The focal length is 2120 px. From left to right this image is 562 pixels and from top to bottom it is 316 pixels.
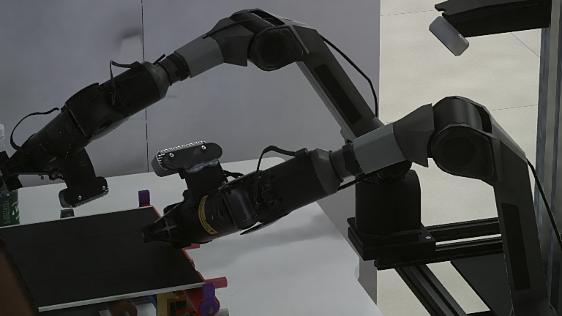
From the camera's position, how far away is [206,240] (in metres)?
2.577

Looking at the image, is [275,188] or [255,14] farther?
[255,14]

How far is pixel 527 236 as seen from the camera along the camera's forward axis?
8.094 ft

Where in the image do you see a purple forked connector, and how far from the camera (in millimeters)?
[206, 296], 2542 millimeters

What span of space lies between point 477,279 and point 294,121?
0.505 m

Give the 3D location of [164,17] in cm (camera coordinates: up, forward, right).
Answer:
(21.7, 326.9, -18.0)

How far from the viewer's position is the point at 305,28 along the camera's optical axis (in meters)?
2.929

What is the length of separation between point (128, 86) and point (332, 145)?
718 millimetres

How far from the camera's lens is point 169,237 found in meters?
2.574

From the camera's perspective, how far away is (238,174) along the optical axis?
2.546 m

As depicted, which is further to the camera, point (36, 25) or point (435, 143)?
point (36, 25)

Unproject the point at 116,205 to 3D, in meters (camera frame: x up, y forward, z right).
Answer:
(-0.071, 3.178, -0.246)

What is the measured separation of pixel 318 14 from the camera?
3380 millimetres

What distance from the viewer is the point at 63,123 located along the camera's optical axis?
2848 mm

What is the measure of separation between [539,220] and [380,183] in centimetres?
30.3

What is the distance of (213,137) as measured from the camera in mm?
3380

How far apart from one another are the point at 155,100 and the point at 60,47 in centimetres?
41.4

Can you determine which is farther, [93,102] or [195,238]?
[93,102]
